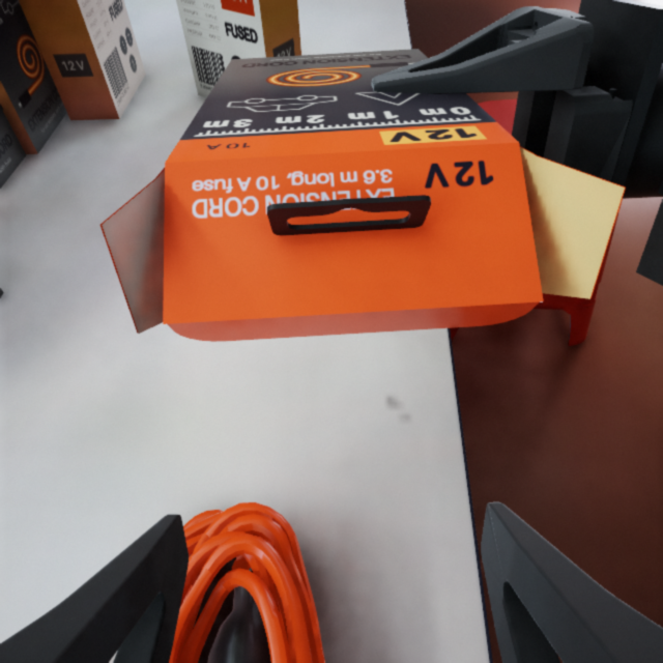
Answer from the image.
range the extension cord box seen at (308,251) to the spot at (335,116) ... 66 mm
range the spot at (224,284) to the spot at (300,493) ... 147 mm
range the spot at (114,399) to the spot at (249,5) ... 346 mm
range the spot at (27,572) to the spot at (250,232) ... 201 mm
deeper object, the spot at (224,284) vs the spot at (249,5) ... the spot at (249,5)
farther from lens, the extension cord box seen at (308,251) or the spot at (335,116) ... the spot at (335,116)
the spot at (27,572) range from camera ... 235 mm
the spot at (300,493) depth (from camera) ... 255 mm
